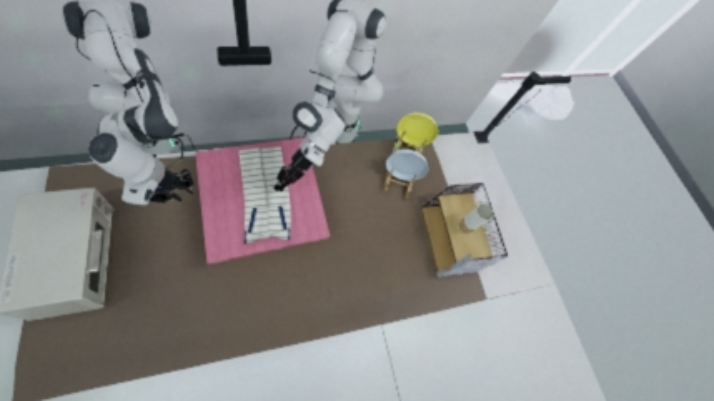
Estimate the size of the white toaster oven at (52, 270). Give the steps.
Actual size ≈ 38.8 cm
Edges: (47, 317), (61, 189)
Size in pixels = √((61 - 47)² + (317 - 189)²) = 129 px
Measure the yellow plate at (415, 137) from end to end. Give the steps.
Actual size ≈ 18.2 cm
Edges: (396, 129), (437, 129)
Size in pixels = 437 - 396 = 41 px
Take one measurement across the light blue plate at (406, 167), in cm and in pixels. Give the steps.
Actual size ≈ 17.9 cm
Edges: (386, 165), (427, 165)
Size in pixels = 427 - 386 = 41 px
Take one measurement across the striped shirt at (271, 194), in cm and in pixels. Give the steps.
Actual size ≈ 16.5 cm
Edges: (245, 196), (289, 193)
Size in pixels = √((289 - 245)² + (196 - 193)²) = 44 px
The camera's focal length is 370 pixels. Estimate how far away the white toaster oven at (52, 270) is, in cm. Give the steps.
Distance from the camera = focal length · actual size / size in pixels = 370 · 38.8 / 129 = 111.3 cm
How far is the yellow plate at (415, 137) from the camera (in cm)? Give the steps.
Distance from the camera = focal length · actual size / size in pixels = 370 · 18.2 / 41 = 164.2 cm
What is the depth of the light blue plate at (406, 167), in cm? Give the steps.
Distance from the camera = focal length · actual size / size in pixels = 370 · 17.9 / 41 = 161.5 cm
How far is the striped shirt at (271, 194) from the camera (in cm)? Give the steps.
Distance from the camera = focal length · actual size / size in pixels = 370 · 16.5 / 44 = 138.8 cm
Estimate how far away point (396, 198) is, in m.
1.668
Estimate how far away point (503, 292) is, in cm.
156.6
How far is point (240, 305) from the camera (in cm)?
133.3
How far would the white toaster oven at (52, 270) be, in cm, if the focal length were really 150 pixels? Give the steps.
Distance from the camera = focal length · actual size / size in pixels = 150 · 38.8 / 129 = 45.1 cm
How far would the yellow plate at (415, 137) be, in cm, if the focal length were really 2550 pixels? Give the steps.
Distance from the camera = focal length · actual size / size in pixels = 2550 · 18.2 / 41 = 1132.0 cm
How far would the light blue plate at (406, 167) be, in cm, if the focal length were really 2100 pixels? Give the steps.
Distance from the camera = focal length · actual size / size in pixels = 2100 · 17.9 / 41 = 916.8 cm
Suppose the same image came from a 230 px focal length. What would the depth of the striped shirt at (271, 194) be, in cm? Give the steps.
Distance from the camera = focal length · actual size / size in pixels = 230 · 16.5 / 44 = 86.2 cm
